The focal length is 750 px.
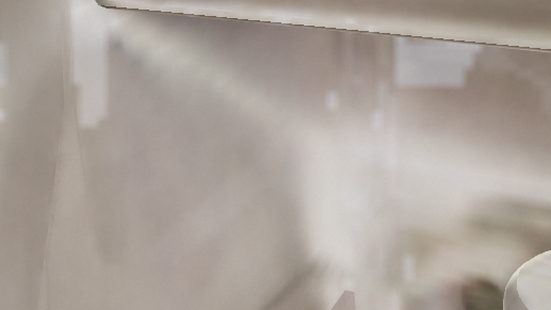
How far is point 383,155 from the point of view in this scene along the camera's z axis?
188 mm

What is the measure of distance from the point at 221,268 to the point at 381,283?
7.2cm

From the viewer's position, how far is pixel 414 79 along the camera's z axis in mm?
174

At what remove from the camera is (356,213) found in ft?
0.64

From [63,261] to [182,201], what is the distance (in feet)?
0.09

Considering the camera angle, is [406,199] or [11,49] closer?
[11,49]

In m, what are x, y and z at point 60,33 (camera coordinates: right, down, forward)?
(-0.029, -0.017, 0.107)

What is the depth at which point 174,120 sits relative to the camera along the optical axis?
0.424 feet

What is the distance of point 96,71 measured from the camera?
11.3 centimetres

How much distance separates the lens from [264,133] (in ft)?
0.51

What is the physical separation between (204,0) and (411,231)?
0.11m

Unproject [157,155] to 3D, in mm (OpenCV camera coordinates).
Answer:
(-19, 0, 127)

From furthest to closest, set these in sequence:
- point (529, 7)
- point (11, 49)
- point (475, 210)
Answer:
point (475, 210) > point (11, 49) > point (529, 7)

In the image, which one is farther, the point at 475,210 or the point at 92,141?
the point at 475,210

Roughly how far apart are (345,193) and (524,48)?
0.359 feet

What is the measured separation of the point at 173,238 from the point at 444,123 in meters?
0.07

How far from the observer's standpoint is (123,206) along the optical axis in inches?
4.81

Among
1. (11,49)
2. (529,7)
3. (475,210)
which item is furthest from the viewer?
(475,210)

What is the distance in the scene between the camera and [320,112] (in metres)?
0.17

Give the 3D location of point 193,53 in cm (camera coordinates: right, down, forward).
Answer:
(-1.4, -1.7, 13.1)

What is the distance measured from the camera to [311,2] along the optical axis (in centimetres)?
9.3
